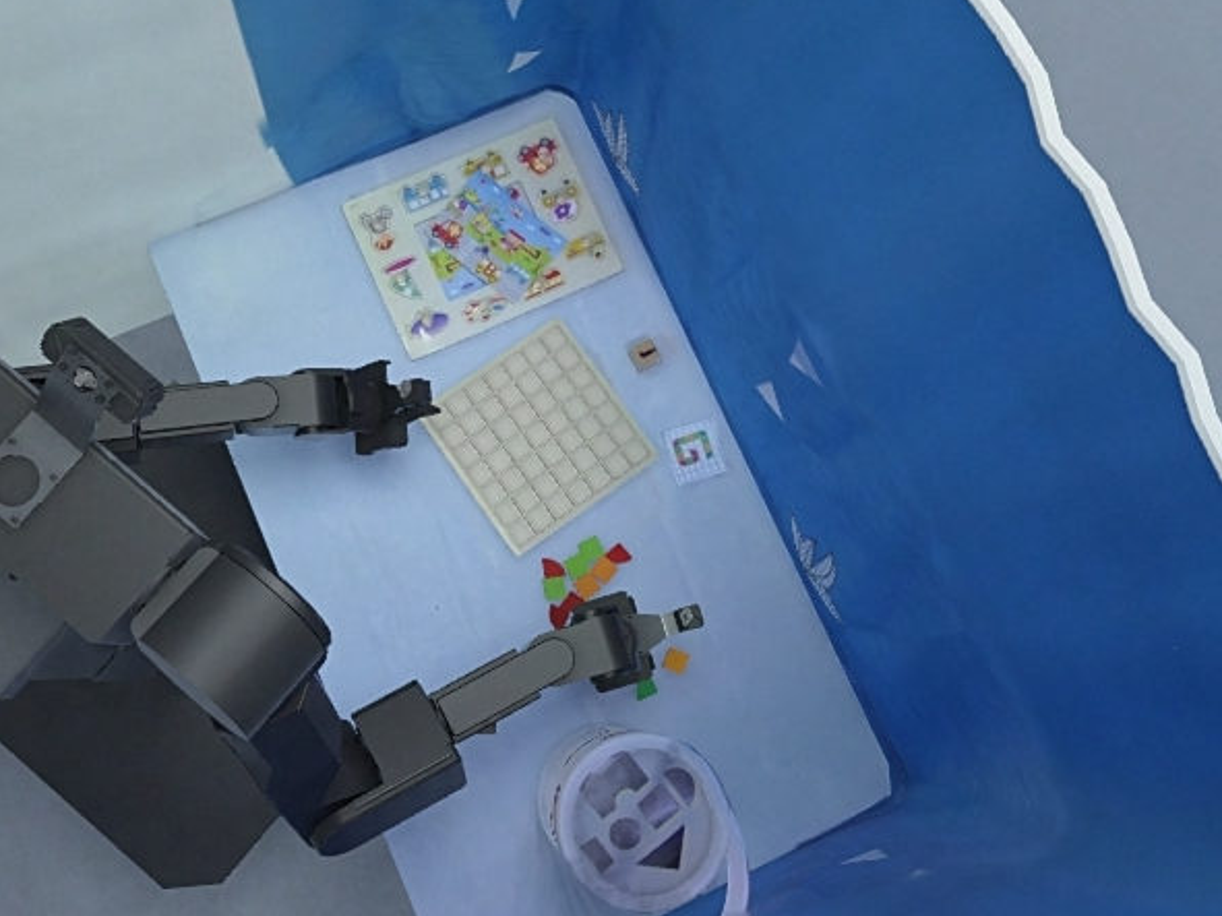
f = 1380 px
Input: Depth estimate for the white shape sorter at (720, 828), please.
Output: 1.43 m
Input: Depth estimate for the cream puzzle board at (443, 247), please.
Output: 1.74 m
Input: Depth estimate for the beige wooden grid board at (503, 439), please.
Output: 1.70 m
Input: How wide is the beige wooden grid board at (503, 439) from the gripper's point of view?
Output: 0.22 m
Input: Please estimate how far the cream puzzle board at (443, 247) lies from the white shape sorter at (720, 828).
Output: 0.77 m
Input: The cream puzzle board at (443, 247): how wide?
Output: 0.29 m
